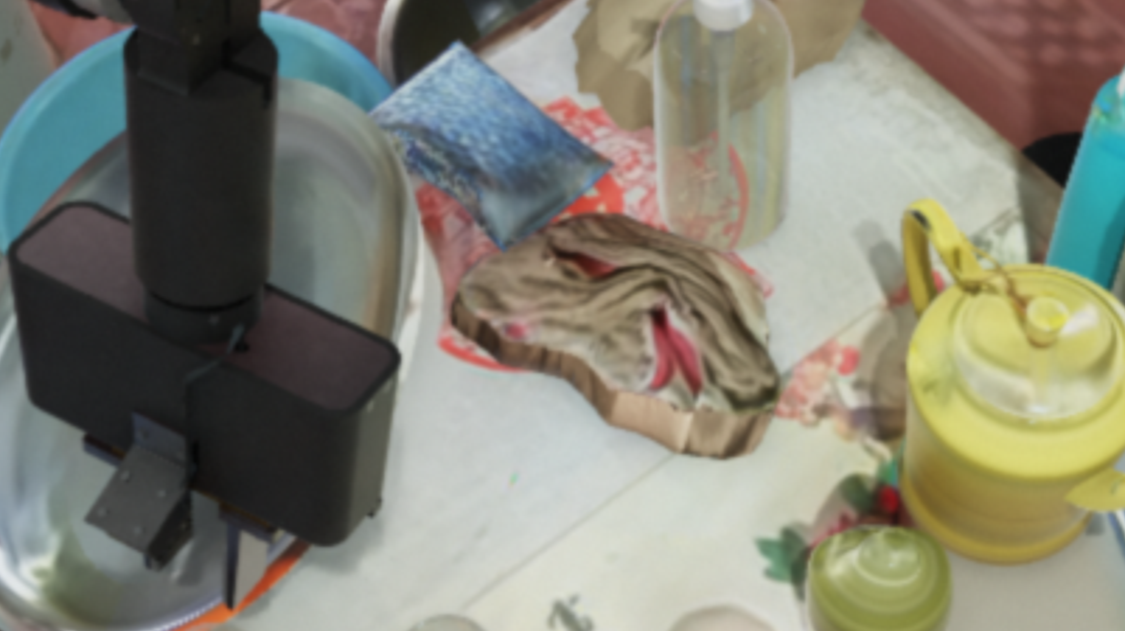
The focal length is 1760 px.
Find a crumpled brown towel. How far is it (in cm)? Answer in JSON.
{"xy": [657, 377], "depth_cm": 90.2}
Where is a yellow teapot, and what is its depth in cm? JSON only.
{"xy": [1053, 489], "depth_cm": 79.4}
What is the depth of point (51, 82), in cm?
158.0
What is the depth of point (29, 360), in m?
0.663
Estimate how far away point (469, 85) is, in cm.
100.5
